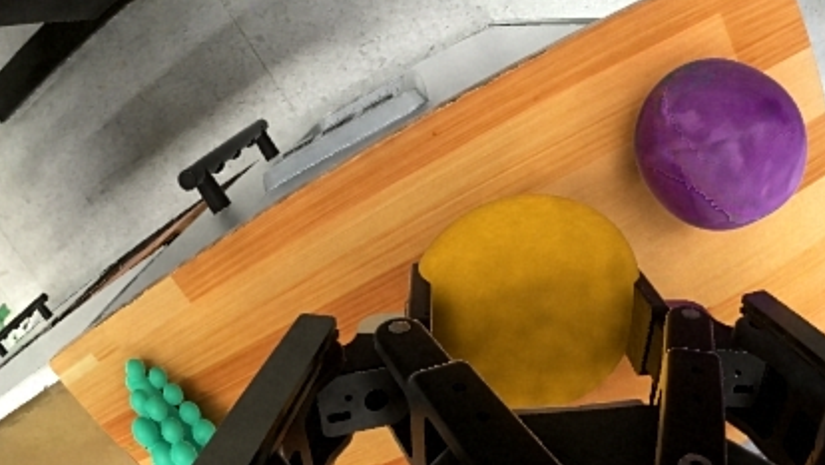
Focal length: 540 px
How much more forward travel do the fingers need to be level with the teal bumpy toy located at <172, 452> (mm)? approximately 5 millimetres
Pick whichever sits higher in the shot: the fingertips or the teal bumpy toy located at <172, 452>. the fingertips
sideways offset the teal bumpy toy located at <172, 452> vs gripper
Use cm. 14.4 centimetres to the left
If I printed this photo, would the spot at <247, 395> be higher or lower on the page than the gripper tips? lower
